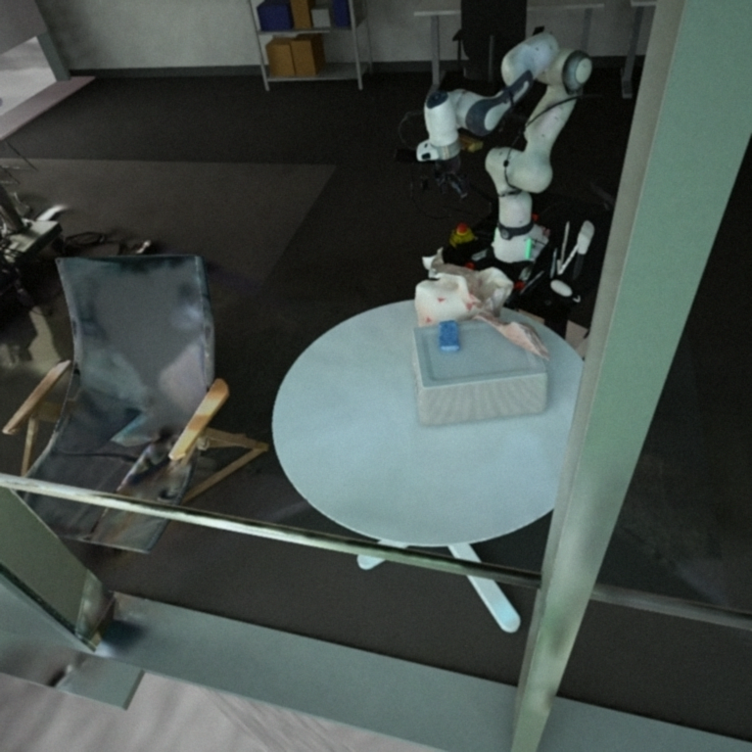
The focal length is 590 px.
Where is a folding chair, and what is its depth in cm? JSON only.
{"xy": [153, 416], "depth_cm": 241.7}
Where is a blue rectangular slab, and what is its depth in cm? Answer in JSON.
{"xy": [446, 333], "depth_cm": 179.4}
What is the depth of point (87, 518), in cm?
216.6
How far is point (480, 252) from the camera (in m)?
2.332
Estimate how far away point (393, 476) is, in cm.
165.7
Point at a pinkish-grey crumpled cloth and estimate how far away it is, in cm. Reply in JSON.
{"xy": [529, 337], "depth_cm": 164.8}
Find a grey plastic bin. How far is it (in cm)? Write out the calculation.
Location: (509, 381)
Endpoints: (413, 377), (543, 362)
Size in pixels = sqrt((543 - 413)^2 + (377 - 362)^2) = 131 px
Physical size ≈ 37.9 cm
Depth = focal length * physical size / size in pixels = 590 * 37.9 / 131 = 170.7 cm
